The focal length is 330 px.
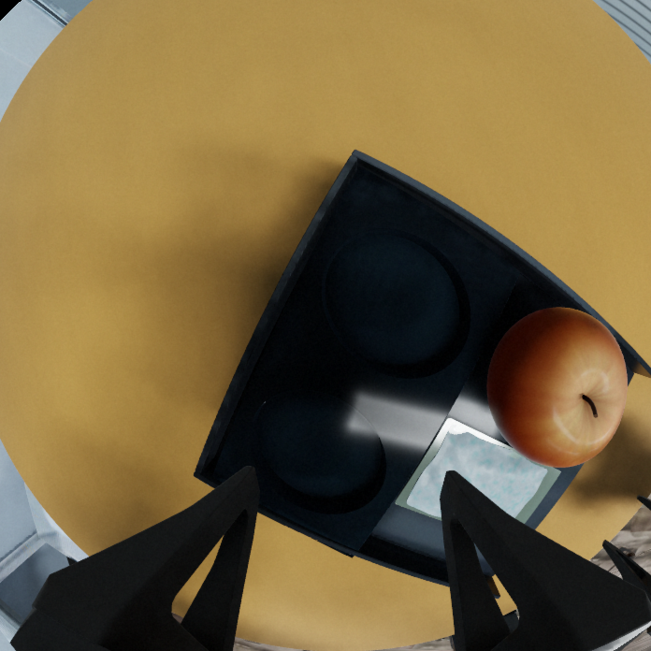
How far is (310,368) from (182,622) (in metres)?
0.129

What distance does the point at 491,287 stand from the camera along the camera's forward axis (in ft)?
0.522

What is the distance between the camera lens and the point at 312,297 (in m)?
0.169

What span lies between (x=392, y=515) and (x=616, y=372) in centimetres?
16.1

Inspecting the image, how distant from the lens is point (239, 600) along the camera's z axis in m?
0.075

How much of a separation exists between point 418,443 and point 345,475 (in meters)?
0.050

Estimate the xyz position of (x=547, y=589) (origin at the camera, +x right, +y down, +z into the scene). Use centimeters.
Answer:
(3.7, 4.3, 3.4)

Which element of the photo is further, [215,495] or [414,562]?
[414,562]

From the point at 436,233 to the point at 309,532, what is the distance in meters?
0.185

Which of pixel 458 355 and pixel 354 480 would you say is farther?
pixel 354 480

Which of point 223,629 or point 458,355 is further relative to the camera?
point 458,355

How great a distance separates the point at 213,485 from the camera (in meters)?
0.175

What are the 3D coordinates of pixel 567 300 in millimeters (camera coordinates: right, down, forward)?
(139, -18, 158)

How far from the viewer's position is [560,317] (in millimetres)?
125

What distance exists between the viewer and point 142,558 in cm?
4.6

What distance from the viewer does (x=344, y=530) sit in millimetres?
173

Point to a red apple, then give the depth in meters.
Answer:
(578, 404), 0.113 meters

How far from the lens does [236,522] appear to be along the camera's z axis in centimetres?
8.9
